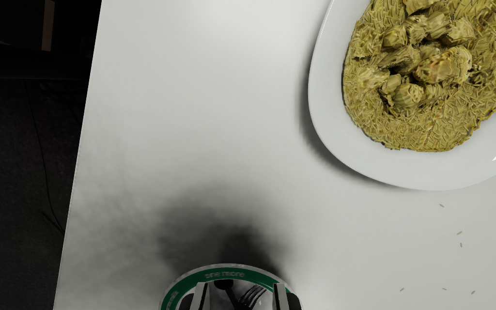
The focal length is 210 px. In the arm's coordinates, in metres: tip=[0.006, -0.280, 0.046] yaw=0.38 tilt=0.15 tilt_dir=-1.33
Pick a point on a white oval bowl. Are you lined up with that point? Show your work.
White oval bowl: at (452, 166)
Spot straight below the gripper: (246, 195)
Error right in the picture ≈ 0.188 m
Error up in the picture ≈ 0.051 m
Picture right, in the arm's axes = (cos(yaw), sin(yaw)) = (cos(0.38), sin(0.38)) = (0.929, 0.371)
Picture up, in the arm's axes = (-sin(yaw), cos(yaw)) = (-0.371, 0.929)
Move = error right × picture right + error up × picture up = 0.188 × (0.929, 0.371) + 0.051 × (-0.371, 0.929) = (0.156, 0.117) m
Goal = tip + move = (0.006, -0.280) + (0.156, 0.117) = (0.162, -0.163) m
Length of the move = √(0.156² + 0.117²) = 0.195 m
Lined up (within 0.02 m)? 0.195 ≥ 0.02, so no
